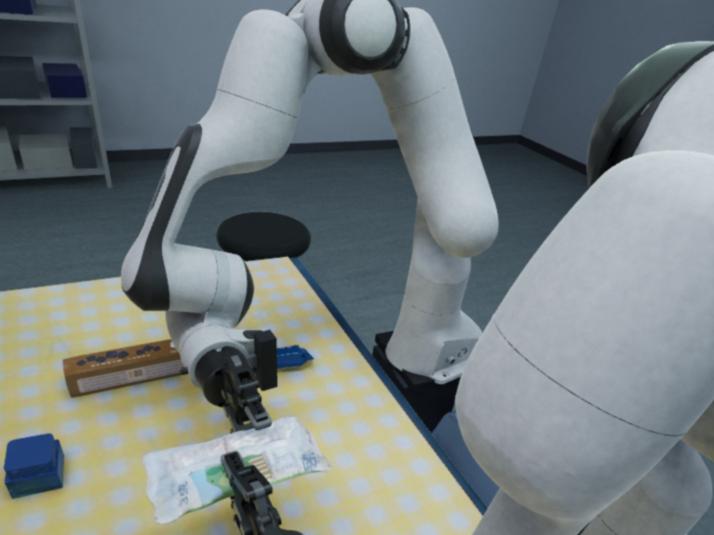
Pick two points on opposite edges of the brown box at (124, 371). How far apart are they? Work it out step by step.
True size ≈ 6.9 cm
Edges: (119, 348), (127, 385)
Size in pixels = √((127 − 119)² + (385 − 348)²) = 38 px
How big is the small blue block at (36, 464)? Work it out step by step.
True size ≈ 8.3 cm
Edges: (4, 470), (64, 459)
Size in pixels = √((64 − 4)² + (470 − 459)²) = 61 px
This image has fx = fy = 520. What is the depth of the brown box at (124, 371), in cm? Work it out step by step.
Depth = focal length × true size / size in pixels = 520 × 6.9 / 38 = 94.4 cm
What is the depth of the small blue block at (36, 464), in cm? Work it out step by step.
Depth = focal length × true size / size in pixels = 520 × 8.3 / 61 = 70.8 cm
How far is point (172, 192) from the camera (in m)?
0.66
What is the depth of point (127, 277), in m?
0.69
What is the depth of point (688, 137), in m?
0.26
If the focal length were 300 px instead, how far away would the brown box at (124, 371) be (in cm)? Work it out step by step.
Depth = focal length × true size / size in pixels = 300 × 6.9 / 38 = 54.5 cm
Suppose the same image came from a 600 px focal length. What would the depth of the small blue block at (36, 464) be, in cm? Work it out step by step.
Depth = focal length × true size / size in pixels = 600 × 8.3 / 61 = 81.6 cm
